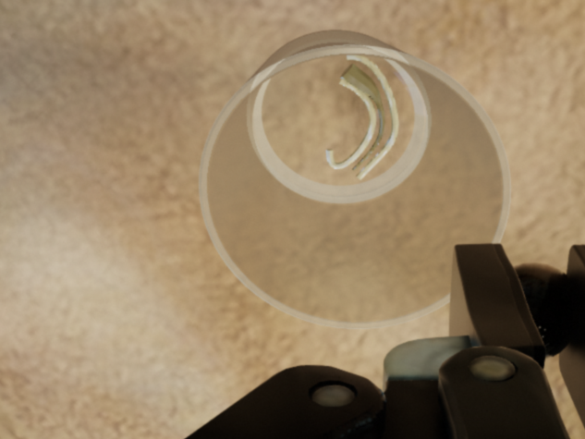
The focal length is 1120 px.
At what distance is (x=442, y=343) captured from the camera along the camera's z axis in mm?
142

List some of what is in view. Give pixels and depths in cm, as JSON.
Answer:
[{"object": "clear cup", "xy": [370, 206], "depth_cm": 23.2}]

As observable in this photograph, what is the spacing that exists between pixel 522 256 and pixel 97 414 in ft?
0.356

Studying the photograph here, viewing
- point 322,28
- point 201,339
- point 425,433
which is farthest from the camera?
point 201,339

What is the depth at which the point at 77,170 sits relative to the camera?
0.248m

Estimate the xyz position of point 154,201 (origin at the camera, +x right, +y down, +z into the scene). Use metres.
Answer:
(-0.031, -0.004, 0.249)

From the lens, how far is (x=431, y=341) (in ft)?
0.466

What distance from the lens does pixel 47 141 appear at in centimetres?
24.7

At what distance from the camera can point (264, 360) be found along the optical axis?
260 mm

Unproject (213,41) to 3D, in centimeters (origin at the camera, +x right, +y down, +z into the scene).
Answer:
(-1.7, -3.8, 23.8)

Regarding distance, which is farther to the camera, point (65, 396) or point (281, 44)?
point (65, 396)

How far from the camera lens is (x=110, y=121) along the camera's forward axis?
9.61 inches

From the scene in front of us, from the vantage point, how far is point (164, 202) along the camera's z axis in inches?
9.81

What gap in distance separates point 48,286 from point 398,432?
0.154 meters

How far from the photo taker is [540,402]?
0.117 m

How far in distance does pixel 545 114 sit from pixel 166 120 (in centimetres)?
8.2
